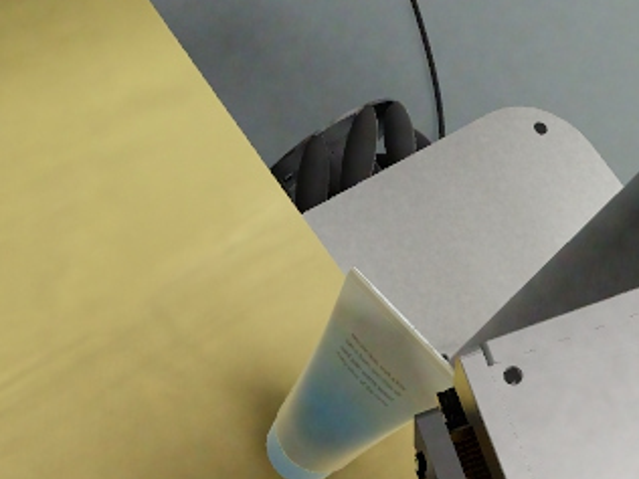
> How far back from the lens is pixel x=508, y=215? Answer in inches. Number only.
47.8
> Find the depth of the blue white cream tube seen at x=348, y=362. Answer in inches. Number only.
19.7
> Work out how far pixel x=330, y=459 is from the camera's viewpoint. Answer in inches. Number only.
21.3
> Is it pixel x=623, y=473 or pixel x=401, y=401 that's farther from the camera?
pixel x=401, y=401
> Find the distance between pixel x=494, y=417 and the blue white cream tube seen at x=348, y=362. Answer in inches. Number only.
6.5
